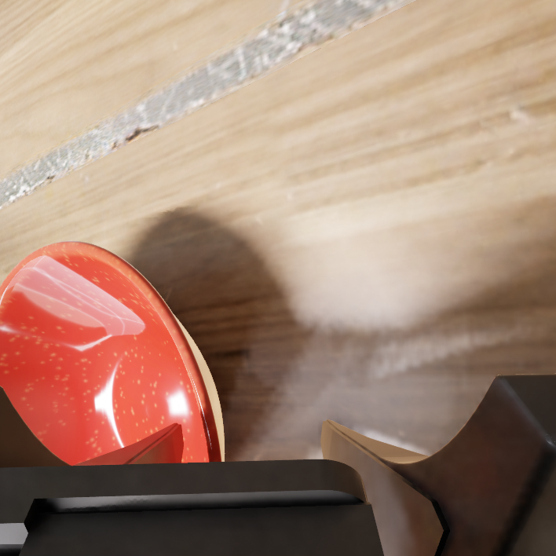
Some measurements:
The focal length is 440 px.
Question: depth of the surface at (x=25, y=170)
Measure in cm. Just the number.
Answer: 29.0

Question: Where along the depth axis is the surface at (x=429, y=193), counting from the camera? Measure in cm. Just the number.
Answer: 15.3

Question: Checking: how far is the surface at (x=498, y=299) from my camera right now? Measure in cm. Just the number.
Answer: 14.3

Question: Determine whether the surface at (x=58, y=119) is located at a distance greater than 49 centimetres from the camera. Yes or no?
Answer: No.

